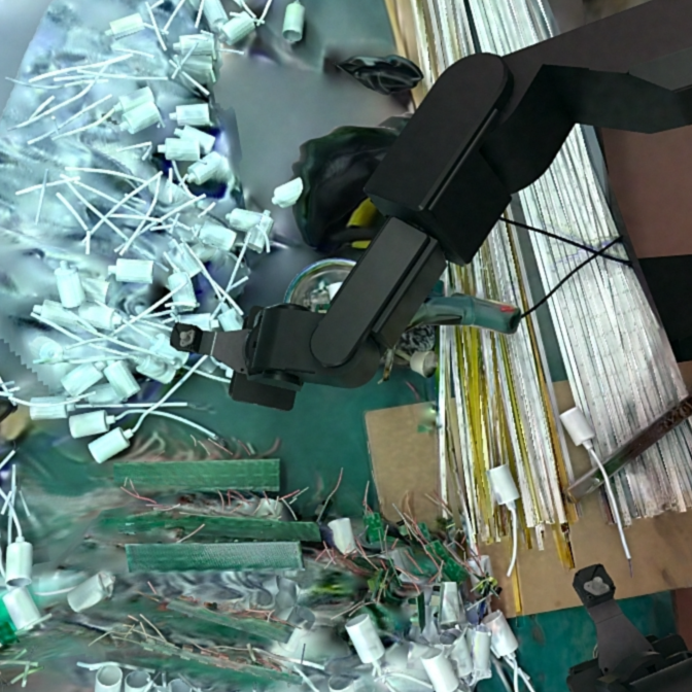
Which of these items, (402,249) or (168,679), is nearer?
(402,249)

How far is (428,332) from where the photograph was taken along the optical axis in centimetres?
101.4

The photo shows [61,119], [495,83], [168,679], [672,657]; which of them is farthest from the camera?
[61,119]

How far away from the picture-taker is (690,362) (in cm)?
103.3

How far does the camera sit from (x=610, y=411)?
1008mm

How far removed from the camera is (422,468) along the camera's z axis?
0.985m

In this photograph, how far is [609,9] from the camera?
69.55 inches

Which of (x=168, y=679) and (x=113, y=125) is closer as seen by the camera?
(x=168, y=679)

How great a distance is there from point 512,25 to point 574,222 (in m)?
0.292

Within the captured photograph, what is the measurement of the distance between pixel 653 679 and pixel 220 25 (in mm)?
910

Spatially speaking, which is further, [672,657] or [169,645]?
[169,645]

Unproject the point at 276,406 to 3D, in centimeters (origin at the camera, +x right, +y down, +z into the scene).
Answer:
(-7.2, 6.3, 84.4)

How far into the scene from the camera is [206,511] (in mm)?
923

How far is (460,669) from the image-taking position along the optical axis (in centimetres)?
84.0

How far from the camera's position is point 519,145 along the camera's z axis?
0.737m

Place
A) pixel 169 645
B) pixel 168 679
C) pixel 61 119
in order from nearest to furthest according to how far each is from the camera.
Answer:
1. pixel 169 645
2. pixel 168 679
3. pixel 61 119

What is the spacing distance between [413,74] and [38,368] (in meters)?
0.605

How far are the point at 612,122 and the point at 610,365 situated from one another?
37.0cm

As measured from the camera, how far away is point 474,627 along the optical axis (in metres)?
0.867

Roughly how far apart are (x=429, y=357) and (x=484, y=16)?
0.512 meters

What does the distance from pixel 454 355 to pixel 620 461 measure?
234 mm

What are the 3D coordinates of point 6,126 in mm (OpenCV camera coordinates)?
(-432, -280, 1026)

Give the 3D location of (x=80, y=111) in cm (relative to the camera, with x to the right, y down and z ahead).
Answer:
(-33.2, -29.3, 100.9)
